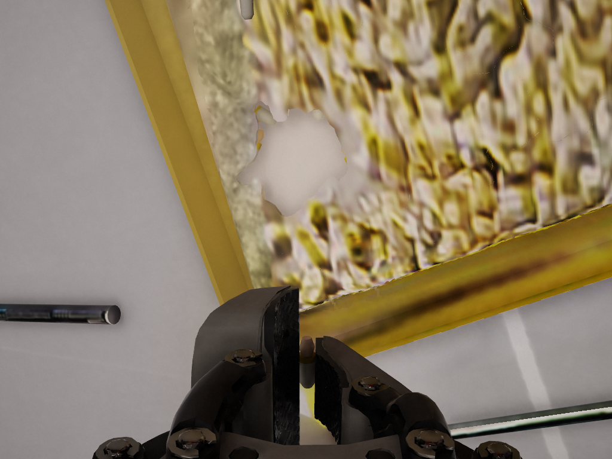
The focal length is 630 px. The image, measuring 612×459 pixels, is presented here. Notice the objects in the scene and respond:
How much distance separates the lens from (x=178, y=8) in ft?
0.898

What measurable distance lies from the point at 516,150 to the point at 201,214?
0.139 metres

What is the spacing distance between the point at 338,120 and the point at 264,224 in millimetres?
57

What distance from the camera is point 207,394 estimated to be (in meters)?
0.128

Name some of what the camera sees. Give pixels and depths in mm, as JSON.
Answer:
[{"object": "black rod", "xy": [60, 315], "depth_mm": 335}]

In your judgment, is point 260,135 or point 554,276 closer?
point 554,276

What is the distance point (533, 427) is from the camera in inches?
9.77

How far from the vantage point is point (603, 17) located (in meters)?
0.211

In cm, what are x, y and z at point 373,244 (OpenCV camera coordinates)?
(2.8, 0.6, 26.1)

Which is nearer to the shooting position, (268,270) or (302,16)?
(302,16)

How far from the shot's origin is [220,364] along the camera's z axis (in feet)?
0.463

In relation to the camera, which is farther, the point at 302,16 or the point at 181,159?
the point at 181,159

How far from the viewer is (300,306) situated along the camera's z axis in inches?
11.02

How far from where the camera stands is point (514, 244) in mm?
242

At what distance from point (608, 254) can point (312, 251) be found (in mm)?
115

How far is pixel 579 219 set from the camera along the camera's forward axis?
0.758 ft

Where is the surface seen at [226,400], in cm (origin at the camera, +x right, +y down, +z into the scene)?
(-1.7, 3.6, 13.1)
